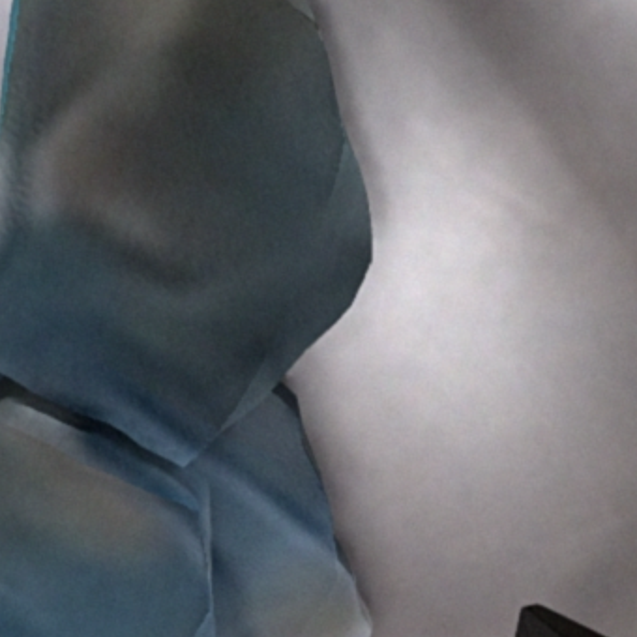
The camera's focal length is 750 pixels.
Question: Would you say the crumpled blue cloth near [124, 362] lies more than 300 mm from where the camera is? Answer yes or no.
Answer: no

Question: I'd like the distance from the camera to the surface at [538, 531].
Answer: I'd say 225 mm.

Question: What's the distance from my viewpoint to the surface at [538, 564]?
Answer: Looks like 234 mm.

